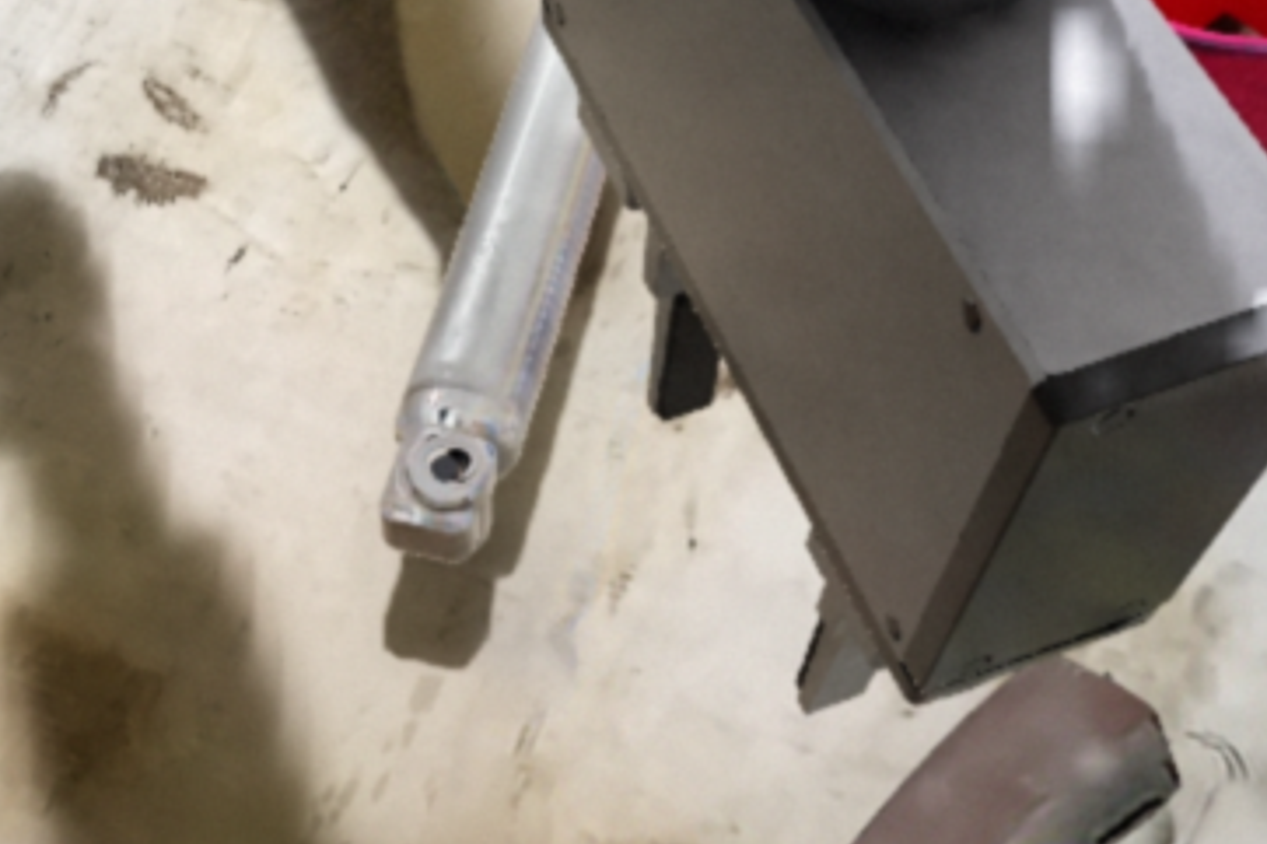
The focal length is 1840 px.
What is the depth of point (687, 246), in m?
0.310
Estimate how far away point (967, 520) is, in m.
0.240
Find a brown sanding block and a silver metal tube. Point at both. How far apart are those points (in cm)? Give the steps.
Brown sanding block: pixel (981, 824), depth ≈ 48.8 cm
Silver metal tube: pixel (512, 306), depth ≈ 52.6 cm
Offset across the image ≈ 18.9 cm
Depth offset = 52.6 - 48.8 = 3.8 cm
Total distance = √(offset across the image² + depth offset²) = √(18.9² + 3.8²) = 19.3 cm
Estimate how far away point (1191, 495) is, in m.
0.246
